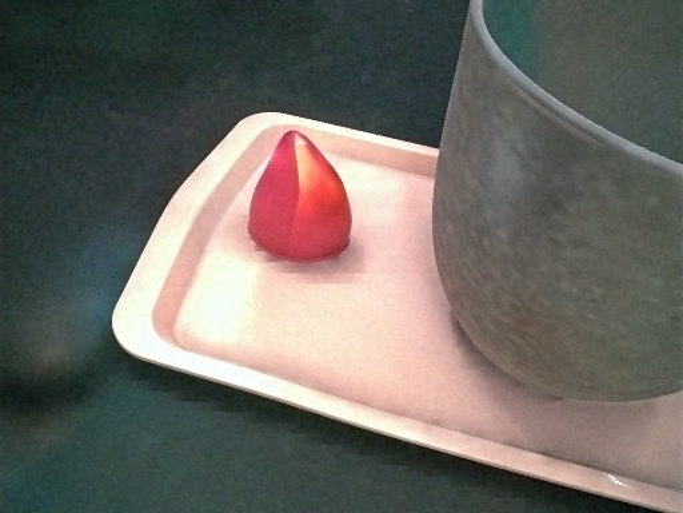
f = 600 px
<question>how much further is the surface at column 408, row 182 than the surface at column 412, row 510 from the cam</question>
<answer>about 4.1in</answer>
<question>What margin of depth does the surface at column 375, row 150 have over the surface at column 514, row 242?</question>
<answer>about 5.2in</answer>
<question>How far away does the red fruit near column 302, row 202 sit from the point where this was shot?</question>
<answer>about 8.6in</answer>
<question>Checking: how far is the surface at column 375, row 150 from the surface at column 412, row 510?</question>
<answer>about 6.5in</answer>
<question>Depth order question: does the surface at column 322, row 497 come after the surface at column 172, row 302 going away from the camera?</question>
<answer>no</answer>
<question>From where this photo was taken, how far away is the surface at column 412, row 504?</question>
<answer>about 7.0in</answer>
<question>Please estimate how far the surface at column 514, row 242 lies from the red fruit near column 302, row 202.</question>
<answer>about 3.5in</answer>
